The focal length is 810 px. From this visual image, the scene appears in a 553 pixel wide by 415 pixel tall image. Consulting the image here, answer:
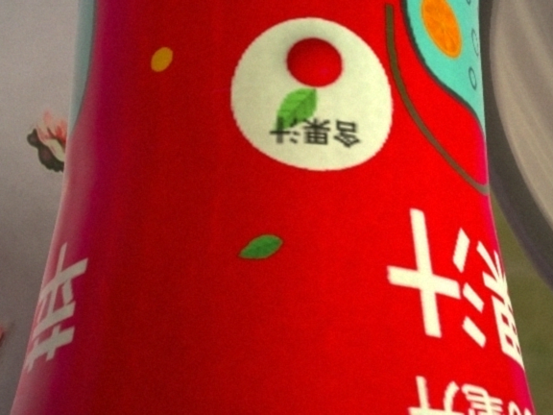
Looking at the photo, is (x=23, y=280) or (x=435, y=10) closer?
(x=435, y=10)

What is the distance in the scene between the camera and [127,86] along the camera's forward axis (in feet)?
0.294

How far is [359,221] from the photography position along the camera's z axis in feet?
0.252

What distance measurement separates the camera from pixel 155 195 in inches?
3.15

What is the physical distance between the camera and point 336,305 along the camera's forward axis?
72 millimetres

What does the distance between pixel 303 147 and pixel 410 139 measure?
13mm

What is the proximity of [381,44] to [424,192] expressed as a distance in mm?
18

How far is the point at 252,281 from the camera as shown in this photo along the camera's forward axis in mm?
72

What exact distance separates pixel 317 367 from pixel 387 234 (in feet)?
0.052

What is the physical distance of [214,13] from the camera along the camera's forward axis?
0.289 feet

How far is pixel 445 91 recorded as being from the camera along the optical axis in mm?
92

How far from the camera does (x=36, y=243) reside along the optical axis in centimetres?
56.9

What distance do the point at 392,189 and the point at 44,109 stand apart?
0.518 meters

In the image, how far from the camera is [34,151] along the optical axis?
560 millimetres

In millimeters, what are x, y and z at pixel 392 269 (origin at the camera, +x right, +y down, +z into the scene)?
(11, 6, 75)

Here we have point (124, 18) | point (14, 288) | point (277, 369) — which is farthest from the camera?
point (14, 288)

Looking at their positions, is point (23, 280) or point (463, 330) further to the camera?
point (23, 280)

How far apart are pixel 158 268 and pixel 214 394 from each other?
14mm

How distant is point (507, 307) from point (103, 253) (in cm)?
4.3

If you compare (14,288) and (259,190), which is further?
(14,288)

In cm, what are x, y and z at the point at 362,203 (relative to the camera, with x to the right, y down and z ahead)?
(0.8, 0.0, 7.8)

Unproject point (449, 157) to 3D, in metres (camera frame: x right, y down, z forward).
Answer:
(0.019, -0.006, 0.088)

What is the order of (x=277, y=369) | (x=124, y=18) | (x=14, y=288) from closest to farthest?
(x=277, y=369) → (x=124, y=18) → (x=14, y=288)
